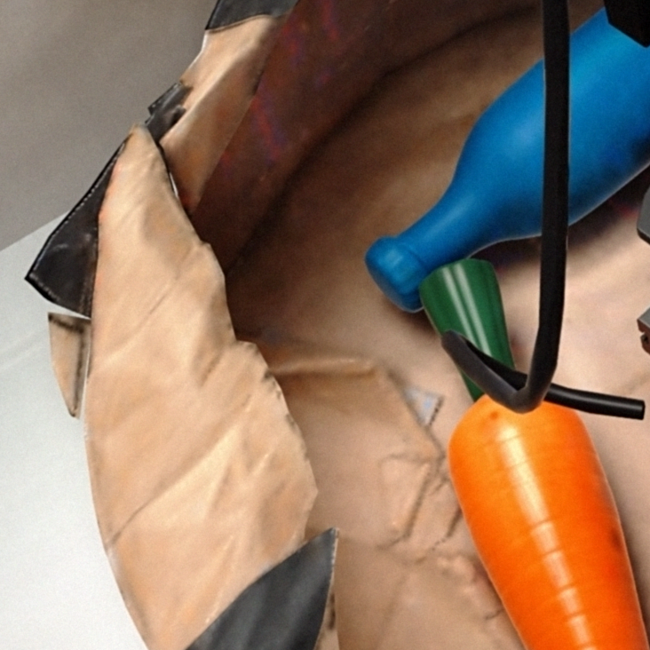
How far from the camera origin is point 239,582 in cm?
38.5

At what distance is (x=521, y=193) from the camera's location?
0.478 metres

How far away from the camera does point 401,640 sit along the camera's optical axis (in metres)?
0.458

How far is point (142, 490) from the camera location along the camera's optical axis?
40.7 centimetres

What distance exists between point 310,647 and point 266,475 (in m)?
0.033

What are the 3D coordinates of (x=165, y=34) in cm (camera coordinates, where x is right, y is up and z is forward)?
(-3.6, 6.6, 50.5)

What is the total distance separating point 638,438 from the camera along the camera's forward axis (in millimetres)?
471

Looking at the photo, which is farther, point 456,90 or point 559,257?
point 456,90

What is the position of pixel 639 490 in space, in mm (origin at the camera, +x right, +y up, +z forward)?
(65, -34, 465)

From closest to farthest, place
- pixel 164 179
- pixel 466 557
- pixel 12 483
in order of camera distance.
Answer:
pixel 164 179
pixel 466 557
pixel 12 483

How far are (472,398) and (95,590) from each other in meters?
0.092

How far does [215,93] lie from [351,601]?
4.32 inches

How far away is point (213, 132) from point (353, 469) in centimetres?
8.6

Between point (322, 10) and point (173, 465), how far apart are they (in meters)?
0.133

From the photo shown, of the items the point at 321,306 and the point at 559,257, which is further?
the point at 321,306

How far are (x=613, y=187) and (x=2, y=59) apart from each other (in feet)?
0.444

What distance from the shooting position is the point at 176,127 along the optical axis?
0.439 metres

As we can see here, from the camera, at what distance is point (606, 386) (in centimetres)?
47.9

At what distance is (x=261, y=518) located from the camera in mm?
385

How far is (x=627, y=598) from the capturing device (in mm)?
432

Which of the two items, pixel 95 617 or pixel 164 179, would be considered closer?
pixel 164 179

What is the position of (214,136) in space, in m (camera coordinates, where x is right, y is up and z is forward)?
(-0.022, 0.037, 0.437)

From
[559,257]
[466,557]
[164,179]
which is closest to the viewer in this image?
[559,257]
